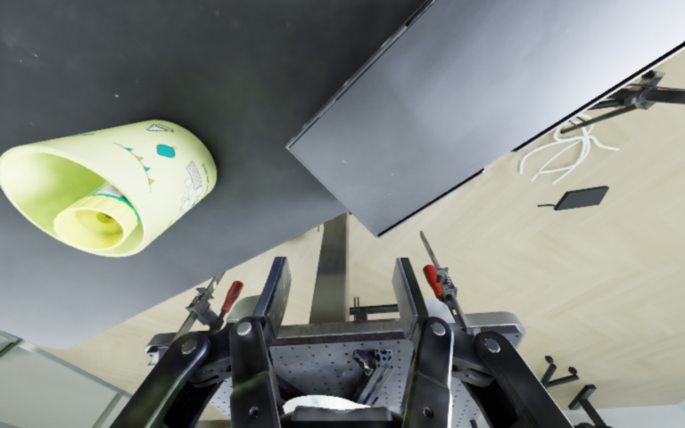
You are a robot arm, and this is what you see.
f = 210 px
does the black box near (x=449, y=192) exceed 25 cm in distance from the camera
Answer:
no
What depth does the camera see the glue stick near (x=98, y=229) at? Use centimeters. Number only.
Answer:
13.9
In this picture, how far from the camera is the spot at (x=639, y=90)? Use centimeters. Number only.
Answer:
48.3
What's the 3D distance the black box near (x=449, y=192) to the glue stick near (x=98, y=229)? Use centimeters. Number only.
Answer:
23.7
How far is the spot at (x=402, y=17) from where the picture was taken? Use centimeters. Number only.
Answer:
16.0
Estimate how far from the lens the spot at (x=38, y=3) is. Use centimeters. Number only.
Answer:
16.0
